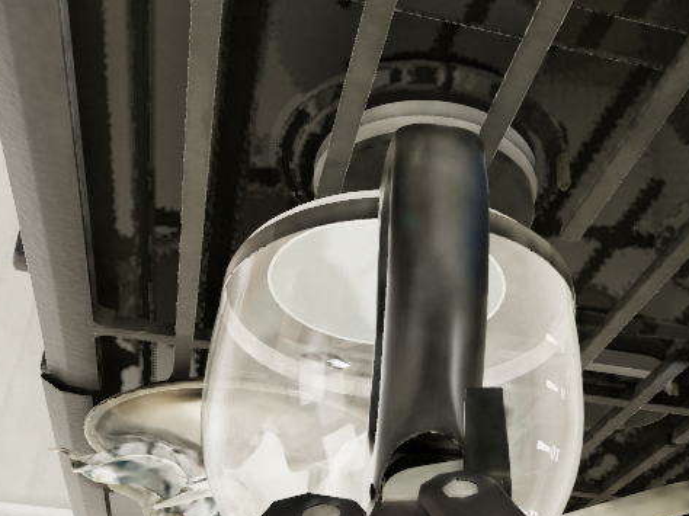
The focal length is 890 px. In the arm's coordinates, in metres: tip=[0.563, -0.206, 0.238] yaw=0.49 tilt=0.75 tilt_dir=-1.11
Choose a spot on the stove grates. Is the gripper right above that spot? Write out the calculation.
Stove grates: pixel (29, 119)
Going straight down, the gripper lands: above the picture
Offset right in the picture ≈ -0.194 m
Offset up in the picture ≈ -0.075 m
Picture right, in the arm's axes = (cos(yaw), sin(yaw)) = (cos(0.49), sin(0.49)) = (0.882, 0.471)
Picture up, in the arm's axes = (-sin(yaw), cos(yaw)) = (-0.471, 0.882)
Move = offset right × picture right + offset up × picture up = -0.194 × (0.882, 0.471) + (-0.075) × (-0.471, 0.882) = (-0.136, -0.158) m
Target = tip + move = (0.563, -0.206) + (-0.136, -0.158) = (0.427, -0.364) m
Distance to move = √((-0.136)² + (-0.158)²) = 0.208 m
Lined up (within 0.02 m)? 0.208 ≥ 0.02, so no
